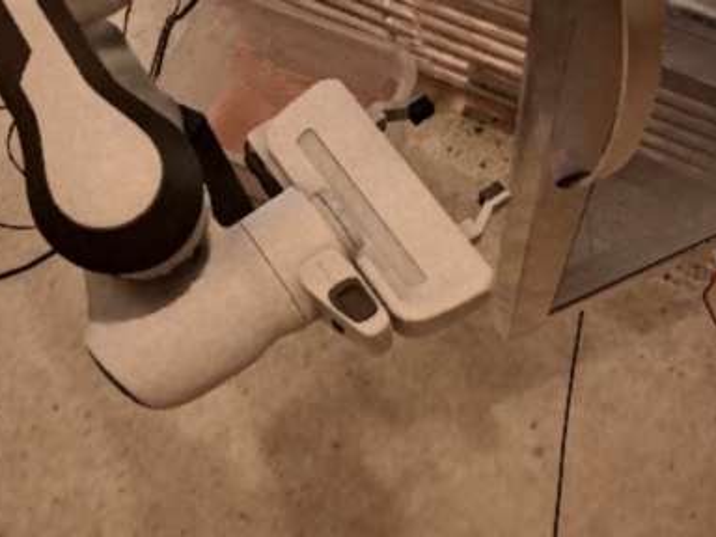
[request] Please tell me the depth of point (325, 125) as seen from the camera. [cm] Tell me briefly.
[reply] In this image, the depth of point (325, 125) is roughly 64 centimeters.
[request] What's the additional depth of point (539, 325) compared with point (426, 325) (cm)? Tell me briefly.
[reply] Behind point (426, 325), at a greater camera distance, sits point (539, 325), by 62 centimeters.
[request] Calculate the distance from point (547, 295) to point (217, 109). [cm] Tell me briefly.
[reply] The estimated distance from point (217, 109) to point (547, 295) is 97 centimeters.
